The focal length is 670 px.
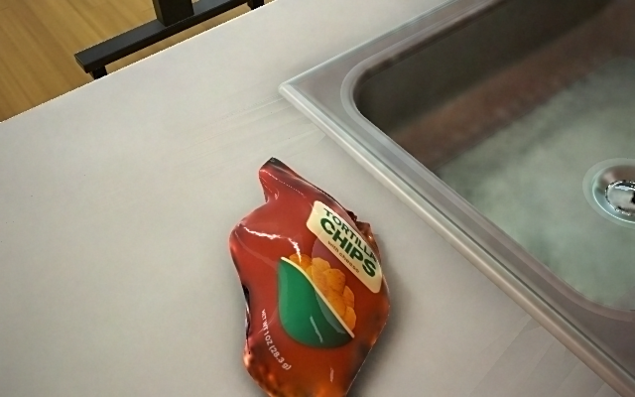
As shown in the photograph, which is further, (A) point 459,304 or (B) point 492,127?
(B) point 492,127

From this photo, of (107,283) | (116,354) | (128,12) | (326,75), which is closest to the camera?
(116,354)

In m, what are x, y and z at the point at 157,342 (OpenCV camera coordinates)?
(-0.099, 0.089, 0.415)

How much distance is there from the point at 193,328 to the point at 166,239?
76mm

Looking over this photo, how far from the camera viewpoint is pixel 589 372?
387mm

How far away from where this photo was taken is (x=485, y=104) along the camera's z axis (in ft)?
2.278

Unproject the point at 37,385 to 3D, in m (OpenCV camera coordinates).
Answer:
(-0.166, 0.111, 0.400)

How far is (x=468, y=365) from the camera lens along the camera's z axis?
1.292 feet

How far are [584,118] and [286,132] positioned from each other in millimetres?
337

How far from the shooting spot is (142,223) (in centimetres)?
47.9

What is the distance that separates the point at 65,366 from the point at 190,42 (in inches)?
12.93

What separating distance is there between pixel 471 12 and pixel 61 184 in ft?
1.282

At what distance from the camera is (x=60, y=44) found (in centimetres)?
212.1

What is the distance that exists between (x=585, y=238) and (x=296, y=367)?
328mm

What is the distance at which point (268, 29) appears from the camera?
2.065 ft

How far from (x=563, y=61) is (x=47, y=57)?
176.0 cm

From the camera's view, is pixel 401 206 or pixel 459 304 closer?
pixel 459 304

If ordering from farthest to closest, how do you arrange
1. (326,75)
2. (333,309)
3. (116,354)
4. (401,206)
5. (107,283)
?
(326,75) → (401,206) → (107,283) → (116,354) → (333,309)

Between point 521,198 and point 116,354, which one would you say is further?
point 521,198

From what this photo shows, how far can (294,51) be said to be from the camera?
0.605 meters

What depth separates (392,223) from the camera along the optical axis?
467 mm

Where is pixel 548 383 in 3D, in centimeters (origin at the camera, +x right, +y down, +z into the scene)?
(13.1, 10.5, 38.4)

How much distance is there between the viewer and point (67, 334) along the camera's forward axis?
0.422m
